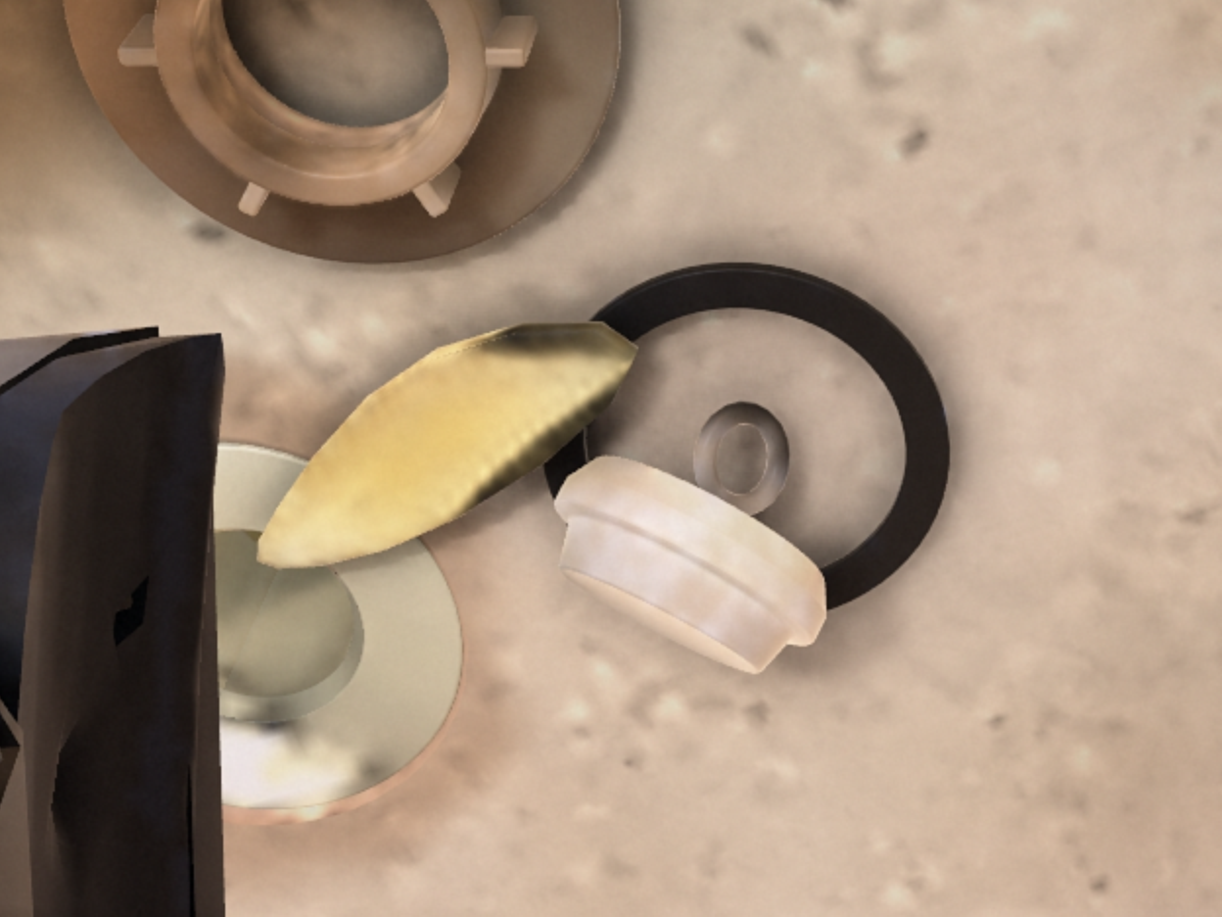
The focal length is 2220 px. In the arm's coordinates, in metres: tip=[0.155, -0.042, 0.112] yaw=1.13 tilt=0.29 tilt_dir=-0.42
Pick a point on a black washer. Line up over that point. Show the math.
Black washer: at (874, 559)
Going straight down, the gripper lands at: (874, 16)
Gap right in the image ≈ -0.001 m
Gap up in the image ≈ -0.069 m
Image right, in the arm's axes = (cos(yaw), sin(yaw)) = (cos(1.13), sin(1.13)) = (0.427, 0.904)
Image up, in the arm's axes = (-sin(yaw), cos(yaw)) = (-0.904, 0.427)
Move = gap right × image right + gap up × image up = -0.001 × (0.427, 0.904) + (-0.069) × (-0.904, 0.427) = (0.062, -0.030) m
Goal = tip + move = (0.155, -0.042) + (0.062, -0.030) = (0.217, -0.072) m
Length of the move = √(0.062² + (-0.030)²) = 0.069 m
Lined up already (within 0.02 m)? 0.069 ≥ 0.02, so no
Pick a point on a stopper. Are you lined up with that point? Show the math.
Stopper: at (658, 561)
Going straight down, the gripper lands at: (874, 16)
Gap right in the image ≈ -0.023 m
Gap up in the image ≈ -0.054 m
Image right, in the arm's axes = (cos(yaw), sin(yaw)) = (cos(1.13), sin(1.13)) = (0.427, 0.904)
Image up, in the arm's axes = (-sin(yaw), cos(yaw)) = (-0.904, 0.427)
Move = gap right × image right + gap up × image up = -0.023 × (0.427, 0.904) + (-0.054) × (-0.904, 0.427) = (0.039, -0.044) m
Goal = tip + move = (0.155, -0.042) + (0.039, -0.044) = (0.194, -0.086) m
Length of the move = √(0.039² + (-0.044)²) = 0.059 m
Lined up (within 0.02 m)? 0.059 ≥ 0.02, so no
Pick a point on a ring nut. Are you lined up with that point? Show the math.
Ring nut: at (341, 202)
Going straight down, the gripper lands at: (874, 16)
Gap right in the image ≈ -0.057 m
Gap up in the image ≈ -0.017 m
Image right, in the arm's axes = (cos(yaw), sin(yaw)) = (cos(1.13), sin(1.13)) = (0.427, 0.904)
Image up, in the arm's axes = (-sin(yaw), cos(yaw)) = (-0.904, 0.427)
Move = gap right × image right + gap up × image up = -0.057 × (0.427, 0.904) + (-0.017) × (-0.904, 0.427) = (-0.009, -0.059) m
Goal = tip + move = (0.155, -0.042) + (-0.009, -0.059) = (0.146, -0.101) m
Length of the move = √((-0.009)² + (-0.059)²) = 0.060 m
Lined up (within 0.02 m)? 0.060 ≥ 0.02, so no
